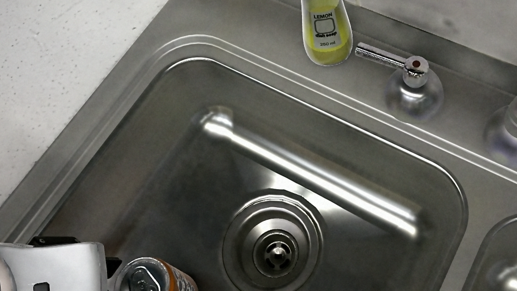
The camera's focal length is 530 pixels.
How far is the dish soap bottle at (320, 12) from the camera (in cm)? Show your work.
Real size ≈ 4.3 cm
Edge pixels: (302, 16), (345, 7)
Size in pixels = √((345 - 302)² + (16 - 7)²) = 44 px
Distance = focal length · real size / size in pixels = 530 · 4.3 / 44 = 51.8 cm
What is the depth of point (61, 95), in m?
0.597
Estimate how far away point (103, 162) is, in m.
0.568
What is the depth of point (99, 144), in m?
0.565
